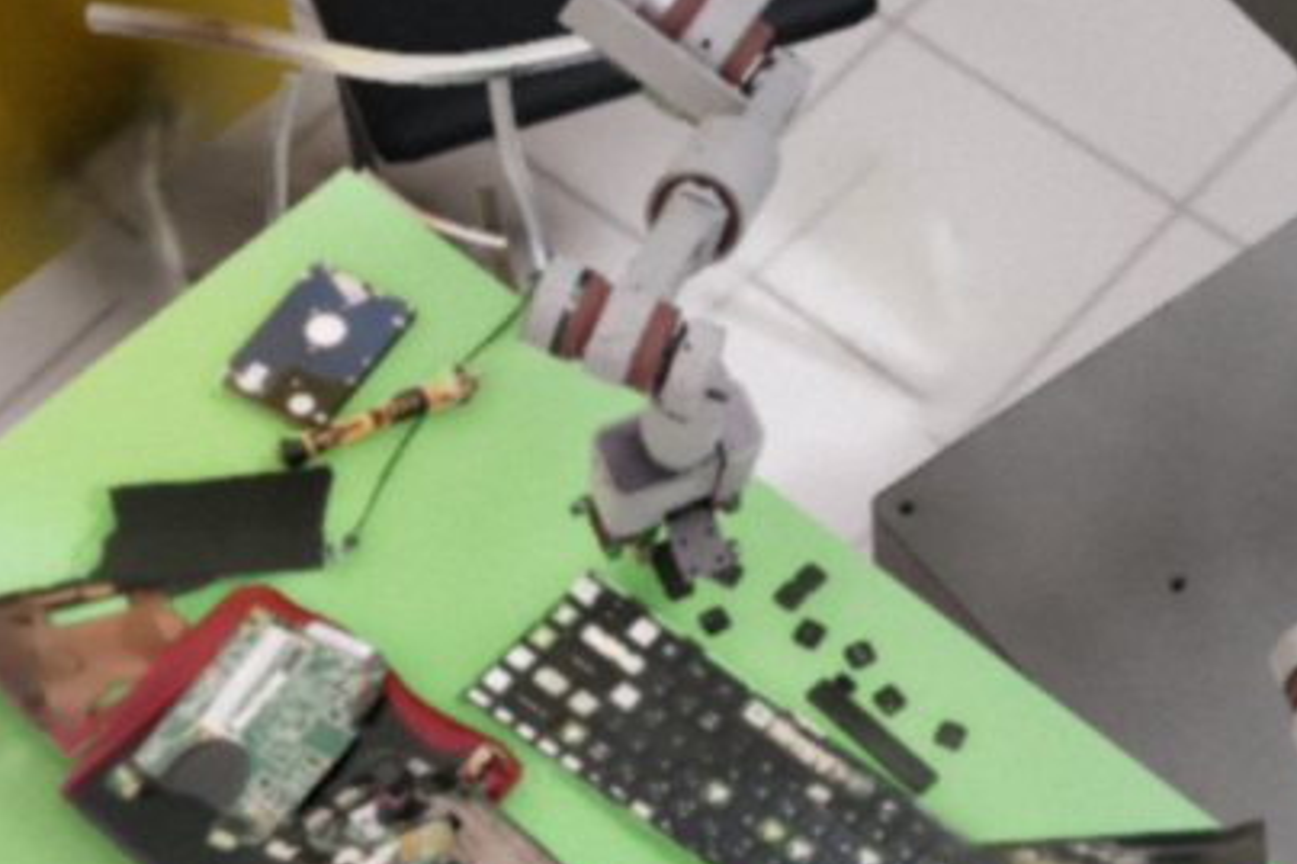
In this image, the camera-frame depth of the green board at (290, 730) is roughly 2.14m.
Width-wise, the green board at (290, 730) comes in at 0.13m.
